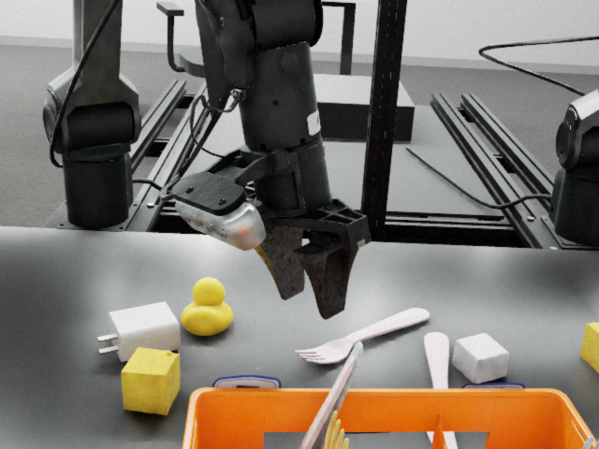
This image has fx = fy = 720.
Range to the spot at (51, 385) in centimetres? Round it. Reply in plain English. Approximately 57 centimetres.
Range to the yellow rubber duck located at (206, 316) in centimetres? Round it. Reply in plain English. Approximately 64 centimetres.
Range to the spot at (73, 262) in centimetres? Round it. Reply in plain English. Approximately 77 centimetres.
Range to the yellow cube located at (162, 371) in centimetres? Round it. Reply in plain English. Approximately 53 centimetres.
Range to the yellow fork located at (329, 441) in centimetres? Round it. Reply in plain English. Approximately 32 centimetres.
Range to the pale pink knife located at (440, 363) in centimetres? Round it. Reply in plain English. Approximately 61 centimetres.
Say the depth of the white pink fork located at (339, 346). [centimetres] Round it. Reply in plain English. Looks like 63 centimetres.
